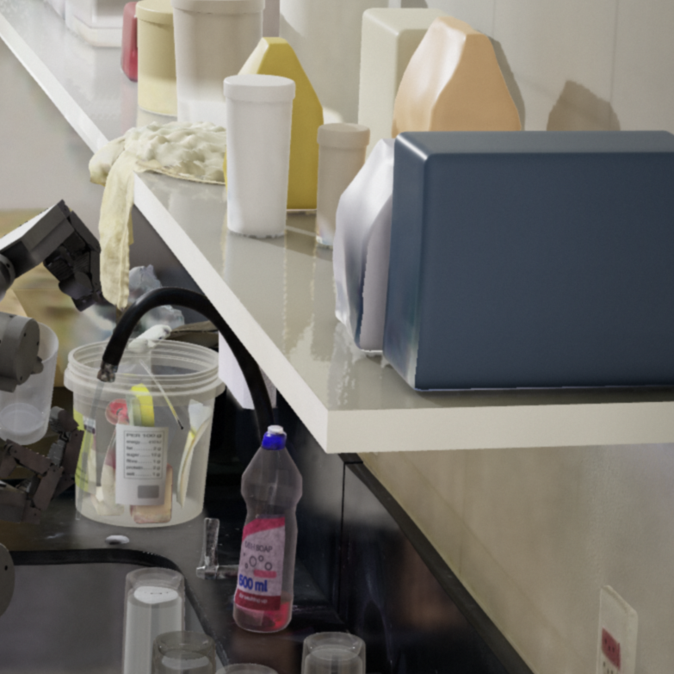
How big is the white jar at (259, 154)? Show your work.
True span ≈ 13.7 cm
Opposite edges: (259, 74), (259, 234)
Span in the image = 234 - 74 = 160 px
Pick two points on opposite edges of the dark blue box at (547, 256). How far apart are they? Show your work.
True span ≈ 18.3 cm
Opposite edges: (547, 131), (547, 389)
Span in the image = 389 - 131 = 258 px
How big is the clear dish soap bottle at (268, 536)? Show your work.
True span ≈ 22.4 cm
Opposite edges: (262, 632), (275, 425)
Span in the image = √((275 - 262)² + (632 - 425)²) = 207 px
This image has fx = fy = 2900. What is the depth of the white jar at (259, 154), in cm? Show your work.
Depth = focal length × true span / span in the image = 2900 × 13.7 / 160 = 248.3 cm
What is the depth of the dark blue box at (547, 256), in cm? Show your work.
Depth = focal length × true span / span in the image = 2900 × 18.3 / 258 = 205.7 cm
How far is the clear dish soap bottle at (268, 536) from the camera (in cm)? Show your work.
Depth = focal length × true span / span in the image = 2900 × 22.4 / 207 = 313.8 cm
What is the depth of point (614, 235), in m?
2.024
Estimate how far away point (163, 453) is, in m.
3.390
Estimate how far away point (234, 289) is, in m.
2.304
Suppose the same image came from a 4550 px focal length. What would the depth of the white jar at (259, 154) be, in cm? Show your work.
Depth = focal length × true span / span in the image = 4550 × 13.7 / 160 = 389.6 cm
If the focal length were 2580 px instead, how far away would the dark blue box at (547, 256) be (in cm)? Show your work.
Depth = focal length × true span / span in the image = 2580 × 18.3 / 258 = 183.0 cm
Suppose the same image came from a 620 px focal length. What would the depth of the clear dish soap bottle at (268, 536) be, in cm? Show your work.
Depth = focal length × true span / span in the image = 620 × 22.4 / 207 = 67.1 cm
